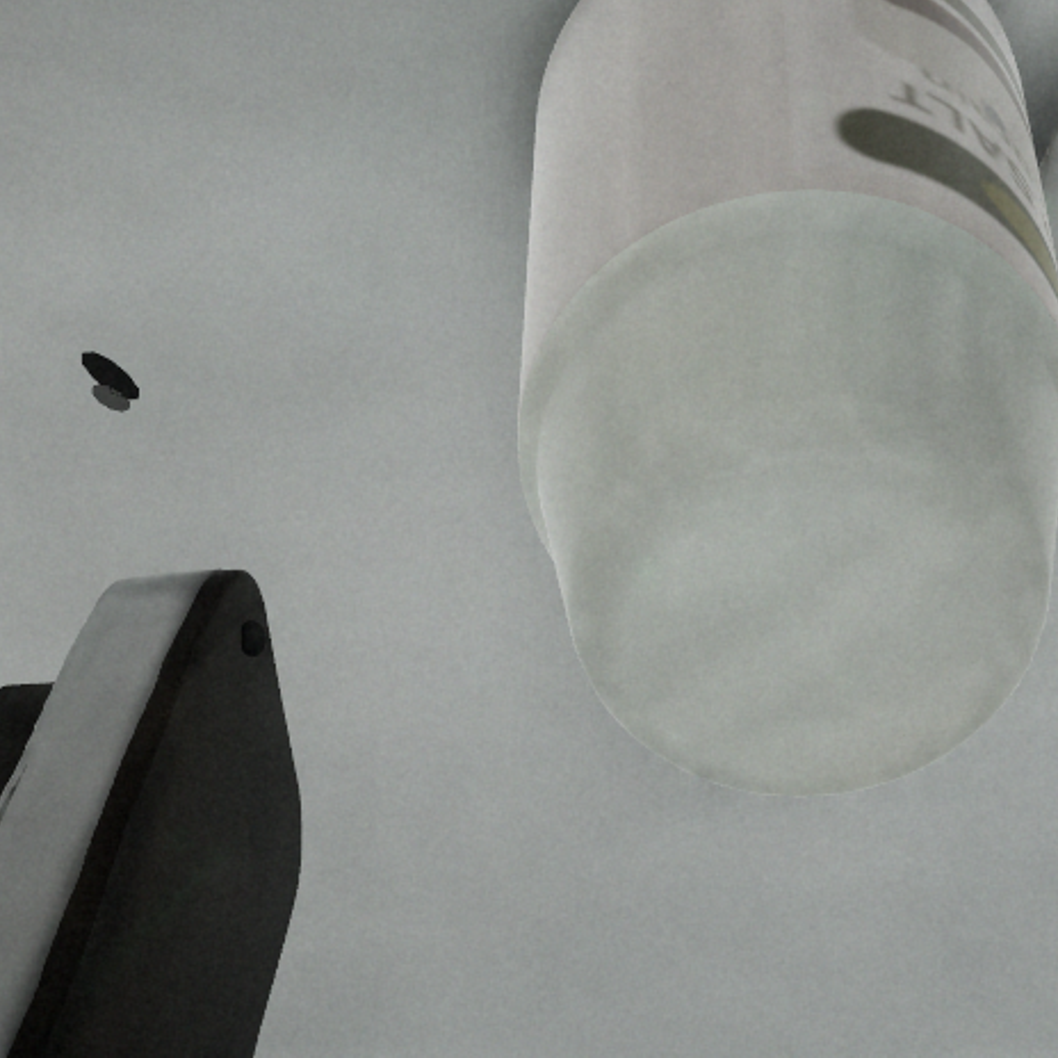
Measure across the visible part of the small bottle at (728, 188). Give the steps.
Real size ≈ 3.7 cm
Edge pixels: (531, 196), (1039, 177)
Apparent size = √((1039 - 531)² + (196 - 177)²) = 508 px
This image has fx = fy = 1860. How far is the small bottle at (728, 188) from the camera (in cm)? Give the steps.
Distance = focal length · real size / apparent size = 1860 · 3.7 / 508 = 13.5 cm
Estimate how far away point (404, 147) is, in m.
0.165
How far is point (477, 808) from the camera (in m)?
0.211
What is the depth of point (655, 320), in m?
0.110
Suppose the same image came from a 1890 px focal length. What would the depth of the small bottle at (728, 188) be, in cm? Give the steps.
Distance = focal length · real size / apparent size = 1890 · 3.7 / 508 = 13.8 cm
